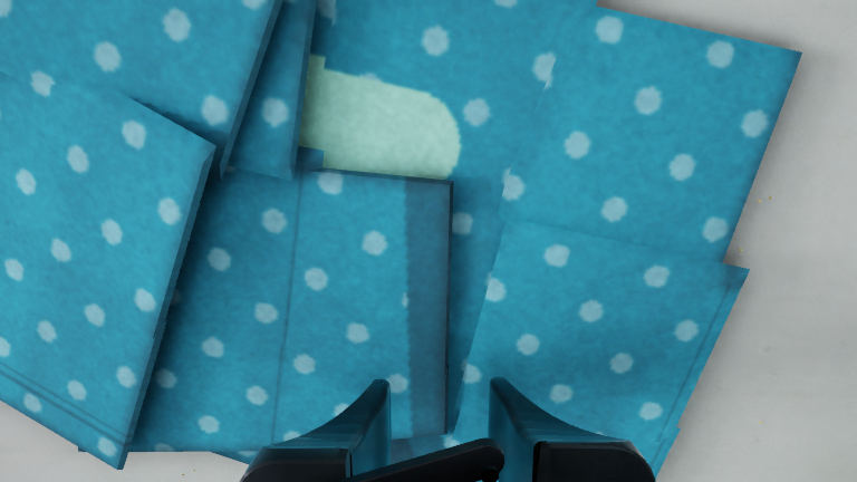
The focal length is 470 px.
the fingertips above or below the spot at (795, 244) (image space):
below
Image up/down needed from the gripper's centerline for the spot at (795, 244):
up
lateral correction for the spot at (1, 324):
left by 16.9 cm
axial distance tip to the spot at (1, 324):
2.2 cm
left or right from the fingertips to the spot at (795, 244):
right
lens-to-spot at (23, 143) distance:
15.6 cm
